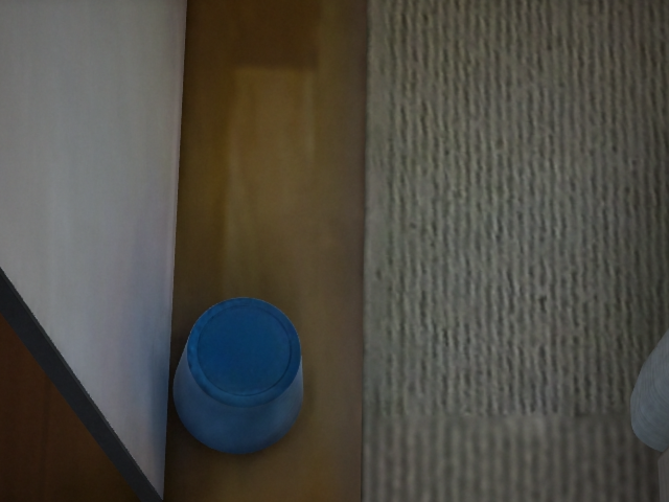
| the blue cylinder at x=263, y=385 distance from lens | 1.03 metres. |
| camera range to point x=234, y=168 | 1.16 metres. |
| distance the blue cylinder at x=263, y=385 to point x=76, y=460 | 0.13 metres. |
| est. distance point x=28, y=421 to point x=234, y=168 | 0.19 metres. |
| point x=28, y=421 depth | 1.10 metres. |
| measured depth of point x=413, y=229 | 1.15 metres. |
